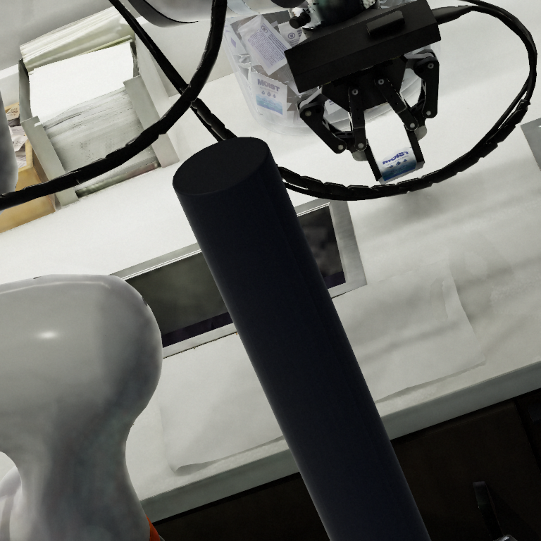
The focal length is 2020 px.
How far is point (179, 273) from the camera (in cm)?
200.1
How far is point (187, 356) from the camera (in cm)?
183.3
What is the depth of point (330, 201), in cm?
197.0
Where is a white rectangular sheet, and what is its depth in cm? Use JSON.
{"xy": [391, 332], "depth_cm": 173.9}
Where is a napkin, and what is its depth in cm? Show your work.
Pixel: (91, 77)
Endpoints: (30, 99), (131, 54)
Apparent size = √((131 − 30)² + (99 − 54)²) = 111 px
Actual size ≈ 12.0 cm
Distance from the camera = focal length × actual size ÷ apparent size = 2020 × 12.0 ÷ 111 = 218.4 cm
